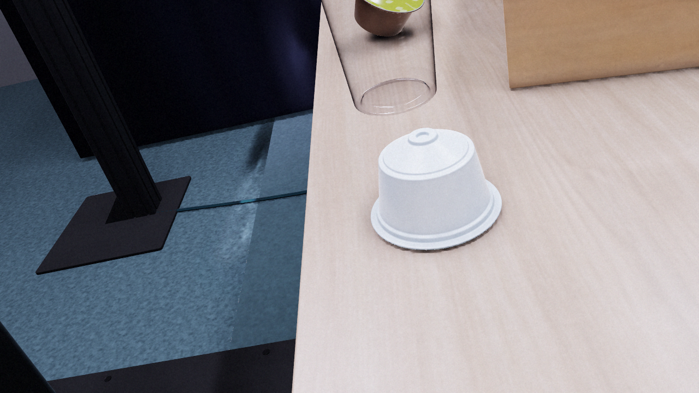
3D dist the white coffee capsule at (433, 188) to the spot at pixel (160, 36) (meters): 1.8
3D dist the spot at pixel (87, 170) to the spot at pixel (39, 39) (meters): 0.7
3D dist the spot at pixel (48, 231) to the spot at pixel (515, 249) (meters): 1.8
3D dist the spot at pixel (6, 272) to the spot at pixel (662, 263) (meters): 1.7
